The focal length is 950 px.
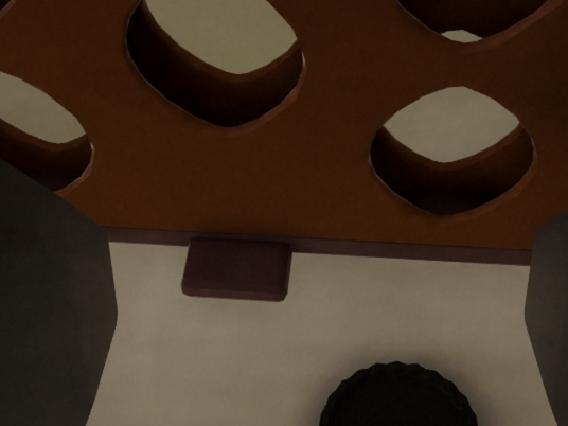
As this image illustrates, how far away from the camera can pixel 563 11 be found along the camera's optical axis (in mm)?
117

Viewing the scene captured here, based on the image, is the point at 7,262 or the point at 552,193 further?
the point at 552,193

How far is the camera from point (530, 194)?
14.6cm

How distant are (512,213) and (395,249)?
0.83 inches

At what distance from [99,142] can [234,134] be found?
0.071ft

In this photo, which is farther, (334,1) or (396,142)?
(396,142)

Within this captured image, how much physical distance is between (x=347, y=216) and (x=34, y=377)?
0.280ft

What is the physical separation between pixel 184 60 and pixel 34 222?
0.08m

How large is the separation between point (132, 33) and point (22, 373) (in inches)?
3.16

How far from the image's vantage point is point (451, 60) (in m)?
0.13

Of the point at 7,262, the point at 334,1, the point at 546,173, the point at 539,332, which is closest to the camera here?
the point at 7,262

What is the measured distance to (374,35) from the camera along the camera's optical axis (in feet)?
0.41

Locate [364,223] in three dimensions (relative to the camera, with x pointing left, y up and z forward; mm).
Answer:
(-13, -2, 156)

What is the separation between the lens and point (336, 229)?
0.16m

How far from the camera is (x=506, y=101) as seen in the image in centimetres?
13.1

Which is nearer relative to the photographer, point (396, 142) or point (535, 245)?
point (535, 245)

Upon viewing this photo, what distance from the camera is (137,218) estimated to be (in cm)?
16.2

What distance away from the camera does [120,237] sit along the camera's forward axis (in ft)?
0.55

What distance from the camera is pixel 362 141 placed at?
0.461 ft

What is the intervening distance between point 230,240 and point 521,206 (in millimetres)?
49

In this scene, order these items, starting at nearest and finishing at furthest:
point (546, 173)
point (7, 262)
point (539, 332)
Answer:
point (7, 262)
point (539, 332)
point (546, 173)

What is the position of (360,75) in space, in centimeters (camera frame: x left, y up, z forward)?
(-1.1, 1.9, 13.0)

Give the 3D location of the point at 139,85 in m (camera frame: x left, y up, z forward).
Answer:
(0.021, 0.018, 0.137)
